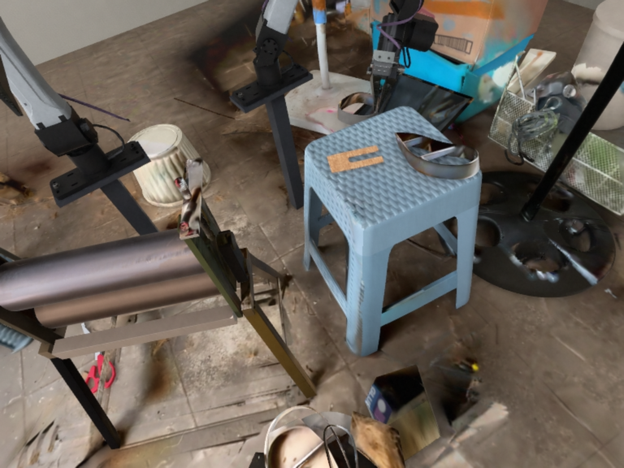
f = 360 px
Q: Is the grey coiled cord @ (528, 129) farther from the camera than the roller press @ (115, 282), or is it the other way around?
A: grey coiled cord
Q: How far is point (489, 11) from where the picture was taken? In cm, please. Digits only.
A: 106.7
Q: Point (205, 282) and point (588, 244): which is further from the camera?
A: point (588, 244)
